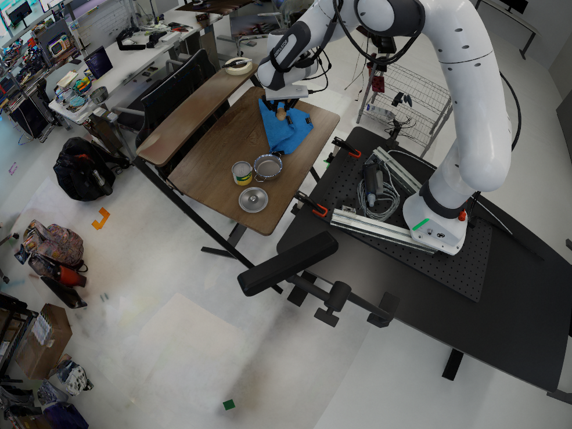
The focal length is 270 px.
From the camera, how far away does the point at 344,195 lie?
32.26 inches

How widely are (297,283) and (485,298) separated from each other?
0.668 meters

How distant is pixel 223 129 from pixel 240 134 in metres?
0.082

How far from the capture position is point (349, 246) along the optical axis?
2.484ft

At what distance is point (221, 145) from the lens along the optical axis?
39.48 inches

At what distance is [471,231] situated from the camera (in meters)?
0.775

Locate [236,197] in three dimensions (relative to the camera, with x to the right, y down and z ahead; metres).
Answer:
(-0.165, -0.056, 0.899)

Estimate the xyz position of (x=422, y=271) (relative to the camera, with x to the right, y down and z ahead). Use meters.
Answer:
(0.397, 0.166, 0.710)

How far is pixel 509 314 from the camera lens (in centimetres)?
64.8

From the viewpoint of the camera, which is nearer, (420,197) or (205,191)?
(420,197)

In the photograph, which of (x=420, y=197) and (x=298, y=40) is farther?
(x=420, y=197)

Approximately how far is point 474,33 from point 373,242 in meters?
0.592

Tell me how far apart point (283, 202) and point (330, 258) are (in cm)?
25.8

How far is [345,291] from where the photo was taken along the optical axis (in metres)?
0.471

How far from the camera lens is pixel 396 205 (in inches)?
31.30

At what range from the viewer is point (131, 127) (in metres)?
1.390

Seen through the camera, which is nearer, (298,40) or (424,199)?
(298,40)
